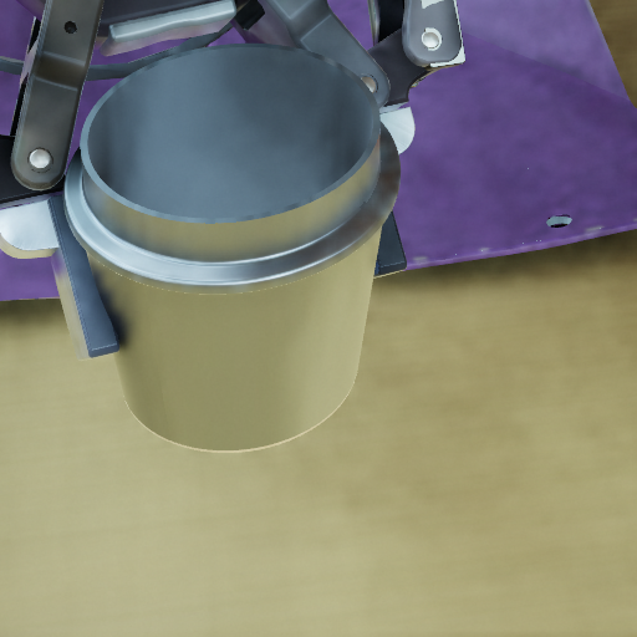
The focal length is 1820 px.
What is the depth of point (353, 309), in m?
0.401
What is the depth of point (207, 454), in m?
0.489
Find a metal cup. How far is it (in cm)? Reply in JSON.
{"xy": [209, 249], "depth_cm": 36.8}
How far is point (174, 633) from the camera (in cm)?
43.4
